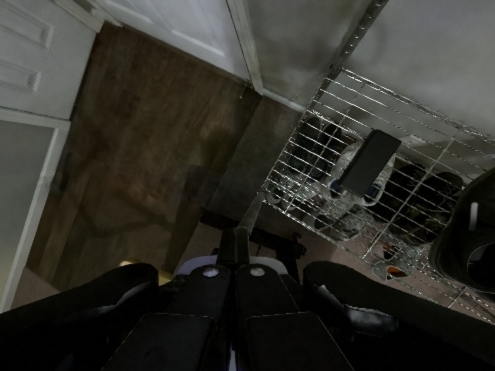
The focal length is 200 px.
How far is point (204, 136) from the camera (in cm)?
119.4
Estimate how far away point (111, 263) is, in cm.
142.8
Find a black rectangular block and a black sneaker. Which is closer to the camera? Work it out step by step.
Black rectangular block: at (365, 167), depth: about 47.4 cm
Black sneaker: at (480, 216), depth: about 41.6 cm
Comparison: 41.6 < 47.4
Answer: black sneaker
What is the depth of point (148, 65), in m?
1.218
